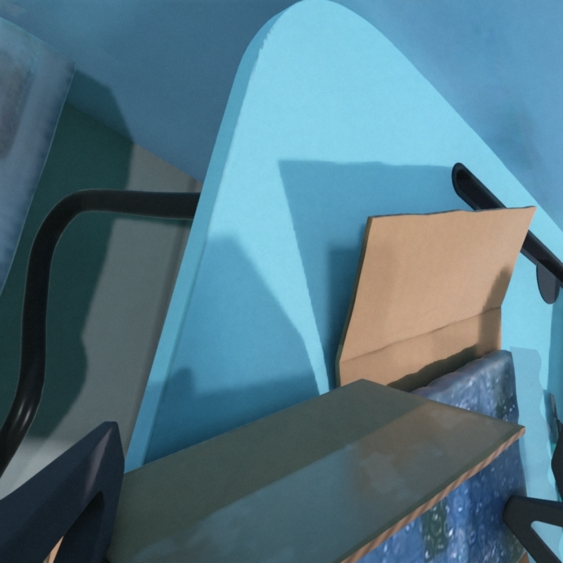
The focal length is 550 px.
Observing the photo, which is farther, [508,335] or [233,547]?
[508,335]

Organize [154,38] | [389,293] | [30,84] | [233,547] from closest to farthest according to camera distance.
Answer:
1. [233,547]
2. [389,293]
3. [30,84]
4. [154,38]

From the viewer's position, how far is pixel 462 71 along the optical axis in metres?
0.309

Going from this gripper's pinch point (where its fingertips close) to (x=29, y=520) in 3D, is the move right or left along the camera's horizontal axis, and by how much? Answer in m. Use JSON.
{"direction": "left", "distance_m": 0.051}

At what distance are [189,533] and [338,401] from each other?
0.282ft

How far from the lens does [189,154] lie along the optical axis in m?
0.468

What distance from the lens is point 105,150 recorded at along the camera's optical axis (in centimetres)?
45.0

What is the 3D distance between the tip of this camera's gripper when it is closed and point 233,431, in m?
0.056

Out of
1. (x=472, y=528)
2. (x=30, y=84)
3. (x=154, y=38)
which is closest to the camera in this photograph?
(x=472, y=528)

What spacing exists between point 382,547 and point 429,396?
72 millimetres

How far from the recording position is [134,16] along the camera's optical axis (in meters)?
0.323

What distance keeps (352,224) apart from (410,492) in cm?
14.3

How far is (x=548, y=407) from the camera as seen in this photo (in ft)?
1.322

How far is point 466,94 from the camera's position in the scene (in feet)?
1.071

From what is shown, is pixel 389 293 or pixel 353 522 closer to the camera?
pixel 353 522

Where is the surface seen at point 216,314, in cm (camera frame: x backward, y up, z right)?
(-19.8, -1.2, -2.3)

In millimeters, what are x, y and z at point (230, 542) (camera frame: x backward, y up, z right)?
(-117, -56, -11)

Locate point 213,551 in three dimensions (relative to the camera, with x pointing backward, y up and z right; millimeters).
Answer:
(-115, -57, -14)

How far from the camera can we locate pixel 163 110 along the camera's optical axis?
0.412 meters

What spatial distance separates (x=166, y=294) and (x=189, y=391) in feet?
0.993

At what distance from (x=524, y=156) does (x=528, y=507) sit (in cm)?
22.3

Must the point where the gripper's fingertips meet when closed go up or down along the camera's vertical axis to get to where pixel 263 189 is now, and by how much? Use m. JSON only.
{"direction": "up", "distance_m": 0.073}

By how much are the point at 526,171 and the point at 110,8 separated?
0.294m

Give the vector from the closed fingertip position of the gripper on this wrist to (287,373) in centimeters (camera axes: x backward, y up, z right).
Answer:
(-9.5, 0.0, -1.1)

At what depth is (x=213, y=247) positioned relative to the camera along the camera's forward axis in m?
0.199

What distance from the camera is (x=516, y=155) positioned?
373mm

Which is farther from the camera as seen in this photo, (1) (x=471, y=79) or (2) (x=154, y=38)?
(2) (x=154, y=38)
